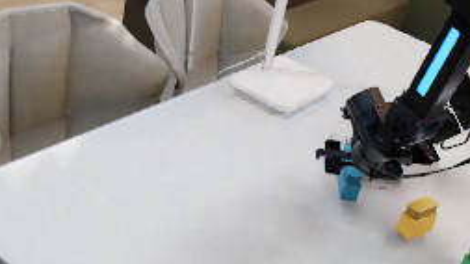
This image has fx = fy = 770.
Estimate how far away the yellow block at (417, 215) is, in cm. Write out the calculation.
Physical size ≈ 7.7 cm
Edges: (410, 239), (424, 197)
Size in the image = √((424 - 410)² + (239 - 197)²) = 44 px
Distance = focal length · physical size / size in the image = 770 · 7.7 / 44 = 134.8 cm
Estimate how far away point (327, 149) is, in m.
1.340
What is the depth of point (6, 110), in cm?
161.6
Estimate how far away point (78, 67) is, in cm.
169.2
